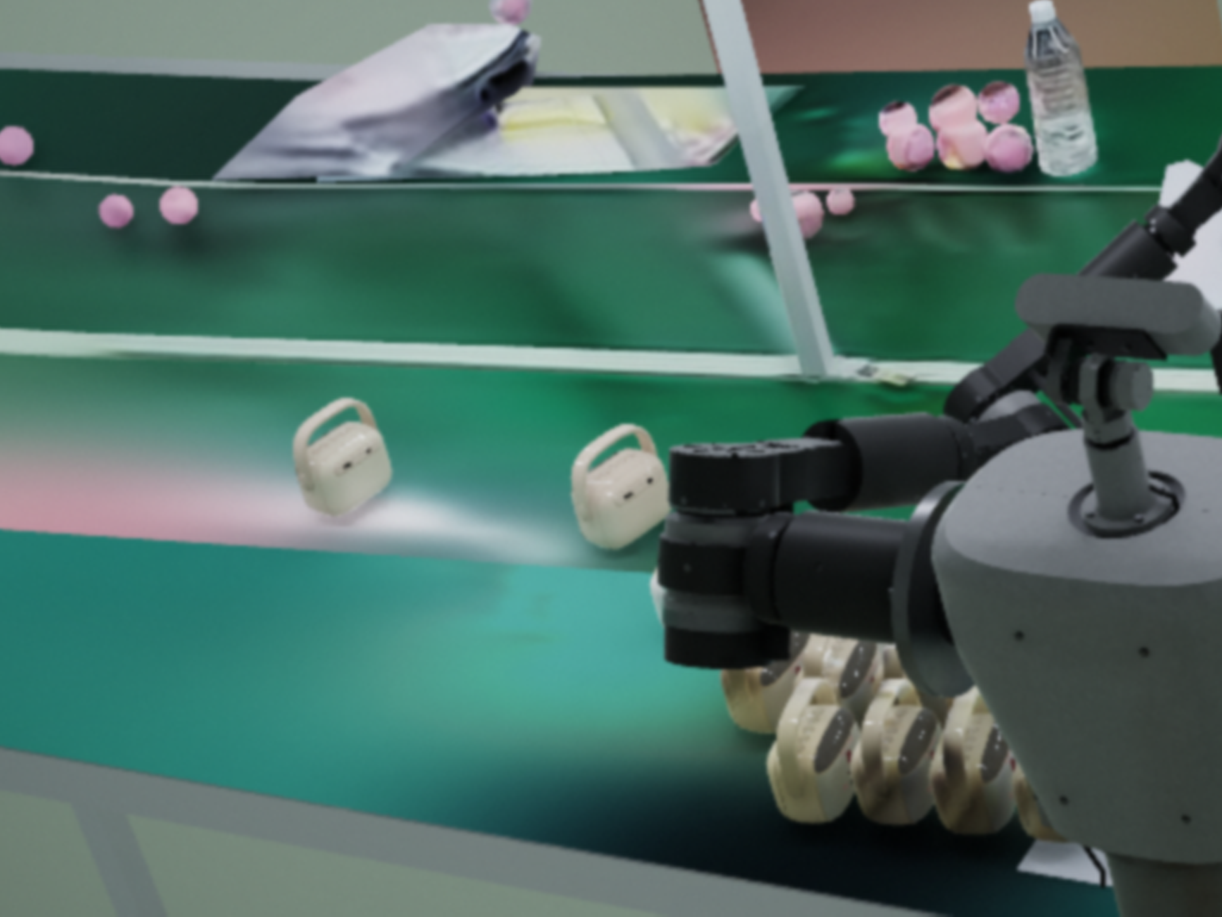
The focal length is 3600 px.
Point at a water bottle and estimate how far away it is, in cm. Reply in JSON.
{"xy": [1051, 127], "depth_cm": 446.1}
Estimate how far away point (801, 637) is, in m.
3.632
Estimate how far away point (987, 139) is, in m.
4.516
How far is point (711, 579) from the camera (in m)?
2.998
